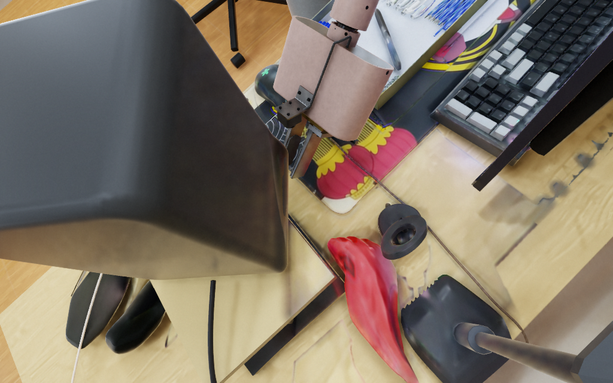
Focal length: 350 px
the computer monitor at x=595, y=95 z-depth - 309 millimetres.
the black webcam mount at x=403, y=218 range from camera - 452 millimetres.
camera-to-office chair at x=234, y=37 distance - 1605 millimetres.
